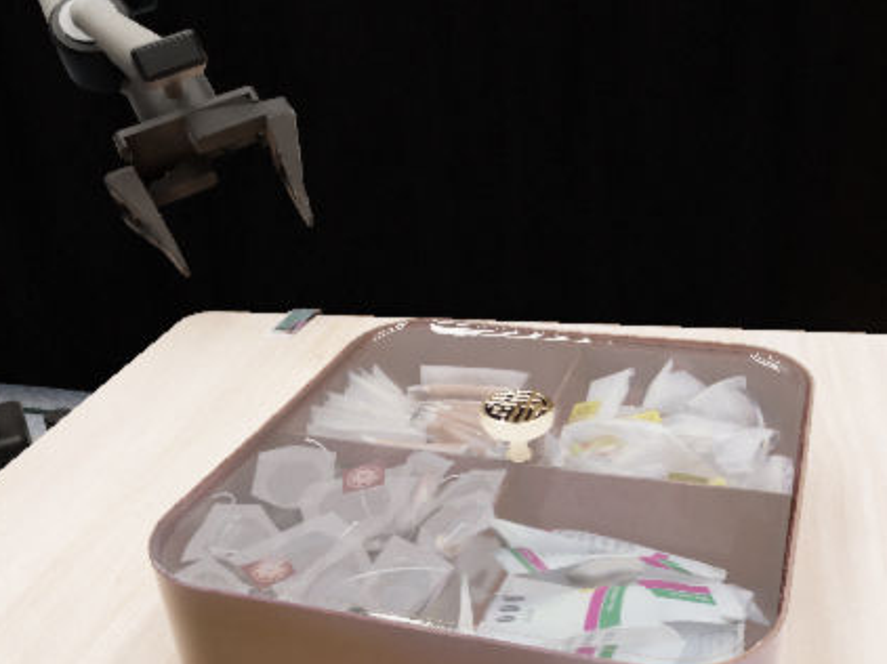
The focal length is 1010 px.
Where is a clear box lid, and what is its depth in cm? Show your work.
Pixel: (656, 513)
Edge pixels: (241, 449), (787, 519)
Size in the image = sqrt((787 - 241)^2 + (519 - 449)^2) = 550 px
Real size: about 25.0 cm
Distance from the camera = focal length * real size / size in the image = 1010 * 25.0 / 550 = 45.9 cm
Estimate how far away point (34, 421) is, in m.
1.91
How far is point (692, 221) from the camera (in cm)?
178.2
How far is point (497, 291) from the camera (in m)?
1.83
